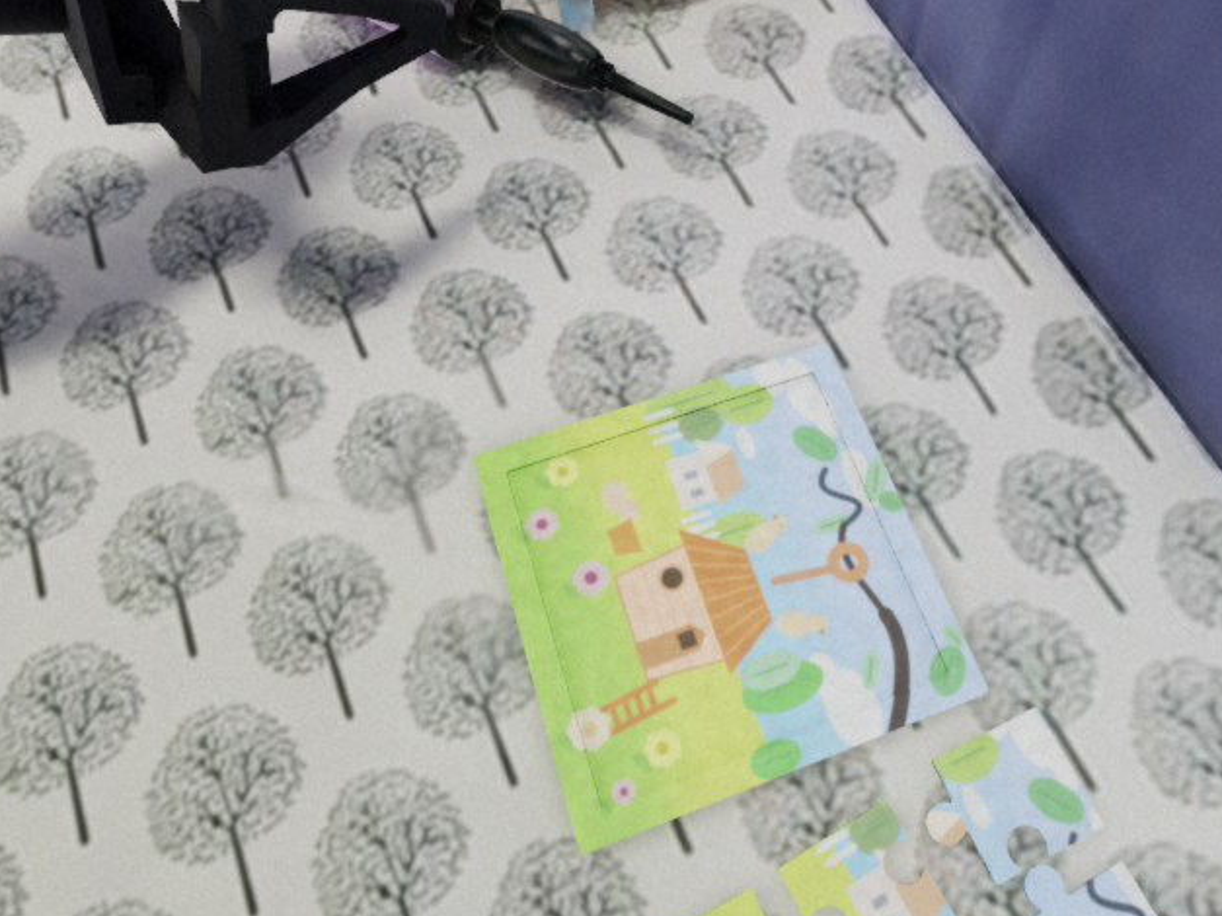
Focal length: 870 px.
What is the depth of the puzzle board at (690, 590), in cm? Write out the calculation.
Real size ≈ 14.7 cm
Edge pixels: (526, 656), (902, 506)
Apparent size = √((902 − 526)² + (656 − 506)²) = 405 px
Depth = focal length × real size / apparent size = 870 × 14.7 / 405 = 31.6 cm
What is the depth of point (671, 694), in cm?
30.2
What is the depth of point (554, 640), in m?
0.31
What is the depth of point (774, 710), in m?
0.30
